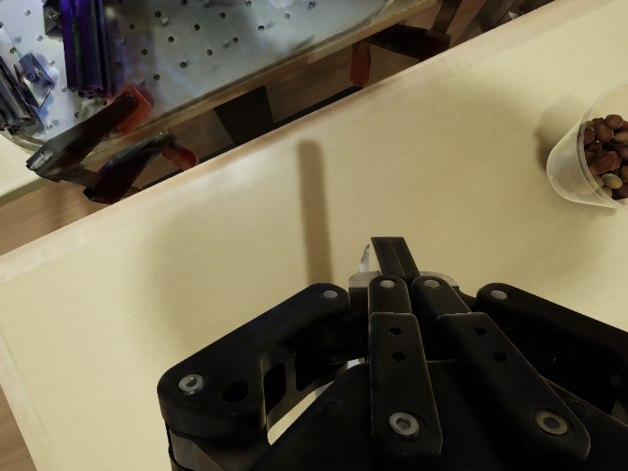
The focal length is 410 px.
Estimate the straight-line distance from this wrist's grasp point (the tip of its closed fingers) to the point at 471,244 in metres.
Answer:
0.179

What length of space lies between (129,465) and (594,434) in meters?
0.330

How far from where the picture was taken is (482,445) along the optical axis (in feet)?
0.248

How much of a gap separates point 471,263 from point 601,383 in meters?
0.219

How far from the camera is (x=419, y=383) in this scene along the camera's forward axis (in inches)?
3.19

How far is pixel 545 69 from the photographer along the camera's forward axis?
335 millimetres

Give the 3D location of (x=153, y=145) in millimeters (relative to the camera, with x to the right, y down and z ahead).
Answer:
(-163, -92, 418)

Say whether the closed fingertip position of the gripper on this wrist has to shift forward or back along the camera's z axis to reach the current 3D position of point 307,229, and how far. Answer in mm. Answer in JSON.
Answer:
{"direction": "forward", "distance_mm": 151}

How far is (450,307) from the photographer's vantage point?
113mm

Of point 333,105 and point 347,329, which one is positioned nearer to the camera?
point 347,329

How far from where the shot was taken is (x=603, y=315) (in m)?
0.323

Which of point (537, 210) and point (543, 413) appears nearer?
point (543, 413)

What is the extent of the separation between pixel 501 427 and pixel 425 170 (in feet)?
0.889

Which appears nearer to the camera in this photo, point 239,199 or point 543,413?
point 543,413

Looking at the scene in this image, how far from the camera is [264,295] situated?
1.049 feet

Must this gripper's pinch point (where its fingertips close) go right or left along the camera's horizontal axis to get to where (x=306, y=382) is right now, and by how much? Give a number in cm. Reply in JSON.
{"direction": "left", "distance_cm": 3.2}

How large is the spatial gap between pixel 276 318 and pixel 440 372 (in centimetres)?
4.2

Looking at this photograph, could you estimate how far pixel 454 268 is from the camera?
32.3 cm

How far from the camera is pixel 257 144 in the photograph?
32.9cm

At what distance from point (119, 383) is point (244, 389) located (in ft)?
0.899

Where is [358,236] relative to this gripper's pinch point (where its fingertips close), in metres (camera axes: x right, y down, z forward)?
(0.005, -0.009, 0.152)

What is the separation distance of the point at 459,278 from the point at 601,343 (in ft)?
0.750

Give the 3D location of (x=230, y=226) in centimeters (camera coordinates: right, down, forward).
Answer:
(-6.6, -0.7, 32.3)

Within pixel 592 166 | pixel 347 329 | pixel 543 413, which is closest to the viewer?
pixel 543 413

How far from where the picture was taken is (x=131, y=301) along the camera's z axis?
318 millimetres

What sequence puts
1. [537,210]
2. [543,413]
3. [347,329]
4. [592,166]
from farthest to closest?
1. [537,210]
2. [592,166]
3. [347,329]
4. [543,413]

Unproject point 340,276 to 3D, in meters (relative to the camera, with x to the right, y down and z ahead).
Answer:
(0.021, 0.032, 0.322)
